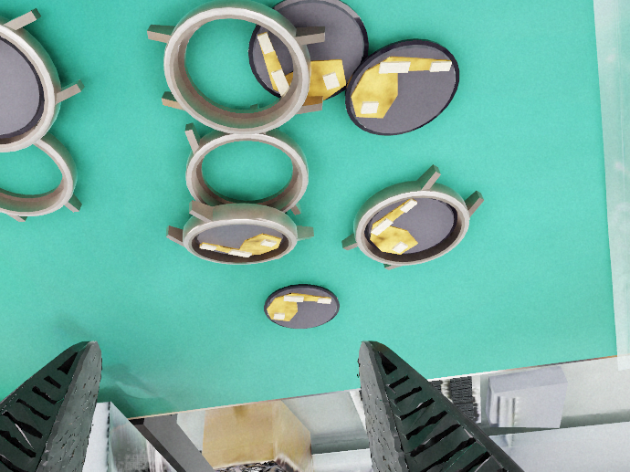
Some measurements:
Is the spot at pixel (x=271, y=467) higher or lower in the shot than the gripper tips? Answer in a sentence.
In the shot, the spot at pixel (x=271, y=467) appears lower than the gripper tips.

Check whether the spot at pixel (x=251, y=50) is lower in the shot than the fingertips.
No.

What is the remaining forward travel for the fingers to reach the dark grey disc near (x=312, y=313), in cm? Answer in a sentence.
Measured along the approach axis, the fingertips are short of the dark grey disc near (x=312, y=313) by 7.8 cm.

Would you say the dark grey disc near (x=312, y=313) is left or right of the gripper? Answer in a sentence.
With the gripper as reference, the dark grey disc near (x=312, y=313) sits to the right.

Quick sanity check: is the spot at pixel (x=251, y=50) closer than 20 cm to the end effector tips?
yes

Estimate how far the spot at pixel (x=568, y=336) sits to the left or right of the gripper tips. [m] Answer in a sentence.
The side-to-side move that centers the gripper on the spot at pixel (x=568, y=336) is 0.170 m right.

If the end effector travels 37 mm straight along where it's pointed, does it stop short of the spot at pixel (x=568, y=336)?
yes

